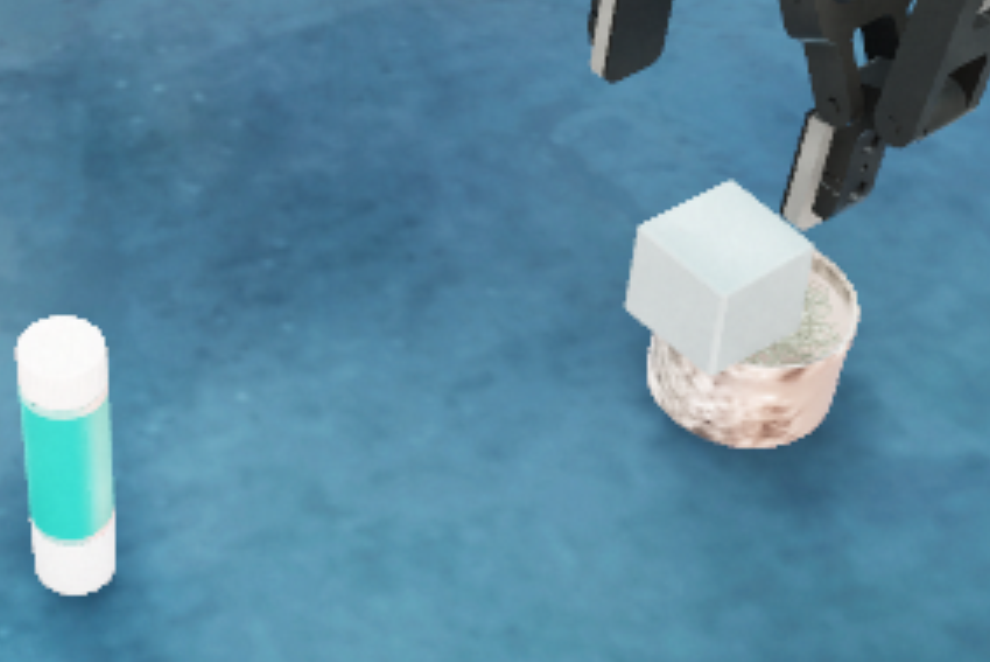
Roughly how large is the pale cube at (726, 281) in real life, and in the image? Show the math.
Real size ≈ 5.7 cm
Edge pixels: (649, 220), (790, 333)
Size in pixels = √((790 - 649)² + (333 - 220)²) = 181 px
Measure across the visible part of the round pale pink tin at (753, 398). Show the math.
Real size ≈ 5.6 cm
Edge pixels: (647, 383), (829, 410)
Size in pixels = √((829 - 647)² + (410 - 383)²) = 184 px
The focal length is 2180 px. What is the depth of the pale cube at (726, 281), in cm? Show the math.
Depth = focal length · real size / size in pixels = 2180 · 5.7 / 181 = 68.7 cm
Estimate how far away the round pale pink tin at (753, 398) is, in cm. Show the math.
Depth = focal length · real size / size in pixels = 2180 · 5.6 / 184 = 66.3 cm
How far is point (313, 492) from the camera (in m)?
0.668
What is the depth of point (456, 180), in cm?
76.6
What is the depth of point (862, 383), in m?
0.699
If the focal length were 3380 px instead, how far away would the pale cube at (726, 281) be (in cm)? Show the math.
Depth = focal length · real size / size in pixels = 3380 · 5.7 / 181 = 106.4 cm
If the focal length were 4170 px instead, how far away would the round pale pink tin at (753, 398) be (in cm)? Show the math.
Depth = focal length · real size / size in pixels = 4170 · 5.6 / 184 = 126.9 cm
